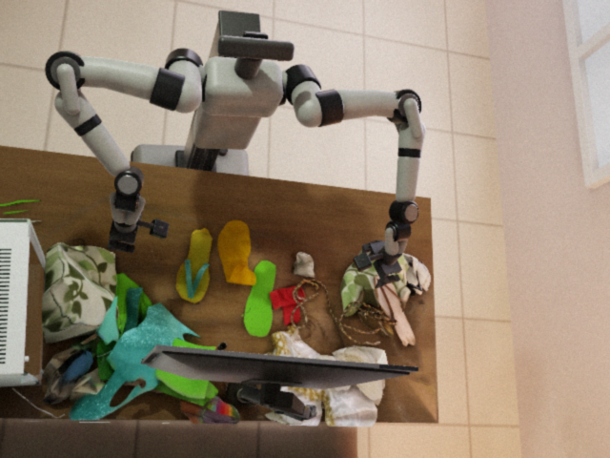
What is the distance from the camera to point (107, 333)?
172.1 centimetres

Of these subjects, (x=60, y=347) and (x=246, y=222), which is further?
(x=246, y=222)

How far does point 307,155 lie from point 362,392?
1.408 meters

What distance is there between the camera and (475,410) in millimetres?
2865

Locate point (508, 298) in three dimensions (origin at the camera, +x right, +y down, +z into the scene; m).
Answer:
(0.977, 0.332, 3.079)

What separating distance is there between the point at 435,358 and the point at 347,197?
0.597 meters

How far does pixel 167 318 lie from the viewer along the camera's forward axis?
6.054 ft

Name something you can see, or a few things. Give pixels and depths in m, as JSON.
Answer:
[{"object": "yellow sandal", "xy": [198, 272], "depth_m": 1.891}, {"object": "leaf print cloth", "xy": [71, 296], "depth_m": 1.646}, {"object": "black monitor", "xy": [323, 371], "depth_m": 1.318}, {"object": "large teal glitter sheet", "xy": [132, 368], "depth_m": 1.731}, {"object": "pale pink fabric", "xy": [386, 295], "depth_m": 1.984}, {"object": "green sole", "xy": [262, 289], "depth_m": 1.969}]

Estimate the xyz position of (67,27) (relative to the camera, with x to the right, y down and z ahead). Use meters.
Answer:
(-1.054, -0.894, 2.844)

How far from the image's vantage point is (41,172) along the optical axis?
188.7 centimetres

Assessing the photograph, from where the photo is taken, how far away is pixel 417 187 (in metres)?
3.114

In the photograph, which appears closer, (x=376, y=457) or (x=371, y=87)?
(x=376, y=457)

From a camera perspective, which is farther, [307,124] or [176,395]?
[176,395]

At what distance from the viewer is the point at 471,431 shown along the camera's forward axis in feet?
9.291

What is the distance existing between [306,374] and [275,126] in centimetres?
184.2

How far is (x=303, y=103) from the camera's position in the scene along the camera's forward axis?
5.241 ft

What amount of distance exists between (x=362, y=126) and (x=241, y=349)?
156.5 cm

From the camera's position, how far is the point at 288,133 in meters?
3.001
